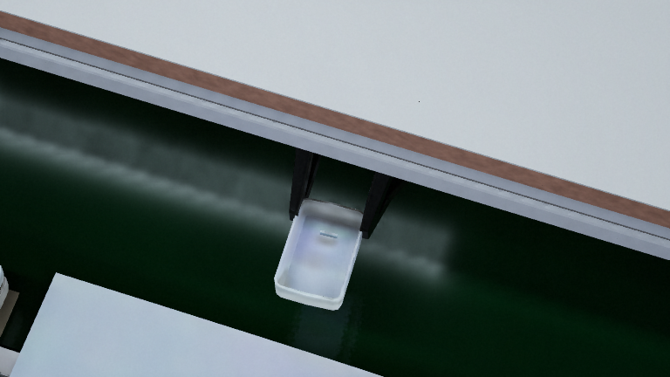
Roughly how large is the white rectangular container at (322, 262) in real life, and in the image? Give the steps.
Actual size ≈ 6.1 cm
Edges: (304, 303), (334, 203)
Size in pixels = √((334 - 304)² + (303 - 203)²) = 104 px
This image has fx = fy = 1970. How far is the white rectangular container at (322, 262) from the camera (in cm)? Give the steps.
Distance from the camera = focal length · actual size / size in pixels = 1970 · 6.1 / 104 = 115.5 cm
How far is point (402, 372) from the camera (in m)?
1.133
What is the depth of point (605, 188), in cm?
72.5
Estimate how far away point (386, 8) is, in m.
0.758
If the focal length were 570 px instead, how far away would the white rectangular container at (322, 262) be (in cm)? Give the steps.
Distance from the camera = focal length · actual size / size in pixels = 570 · 6.1 / 104 = 33.4 cm
